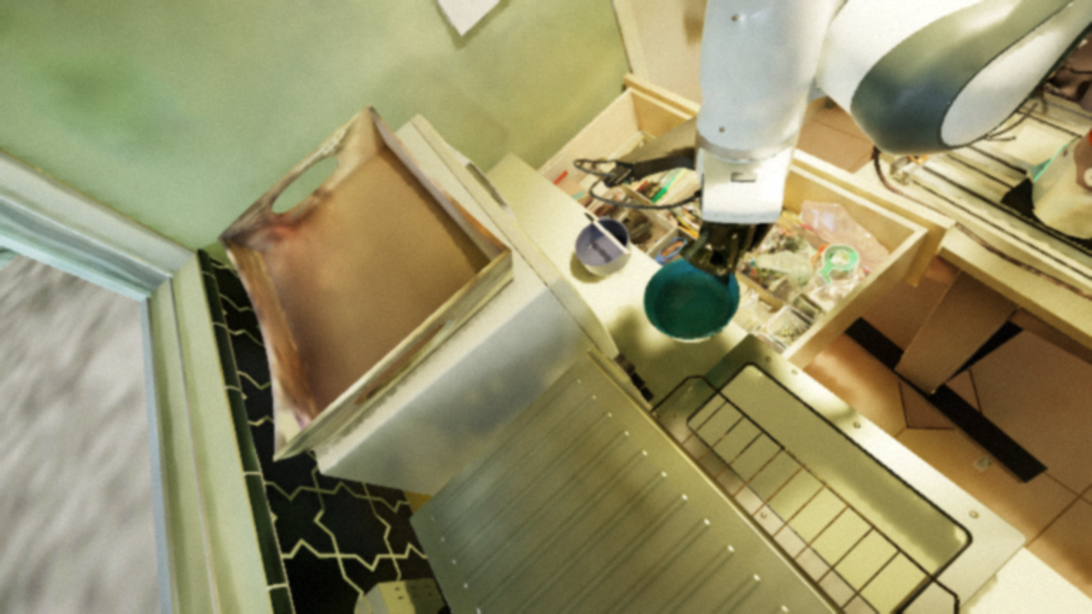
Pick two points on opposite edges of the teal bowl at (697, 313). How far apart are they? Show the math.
Physical size ≈ 11.5 cm
Edge pixels: (645, 288), (733, 315)
Size in pixels = sqrt((733 - 645)^2 + (315 - 288)^2) = 92 px
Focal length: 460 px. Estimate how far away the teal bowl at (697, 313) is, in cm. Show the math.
Distance from the camera = focal length * physical size / size in pixels = 460 * 11.5 / 92 = 57.5 cm
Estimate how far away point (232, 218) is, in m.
0.918
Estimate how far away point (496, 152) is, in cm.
117.1
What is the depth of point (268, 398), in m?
0.744
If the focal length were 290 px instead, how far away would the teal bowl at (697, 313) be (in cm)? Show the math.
Distance from the camera = focal length * physical size / size in pixels = 290 * 11.5 / 92 = 36.2 cm
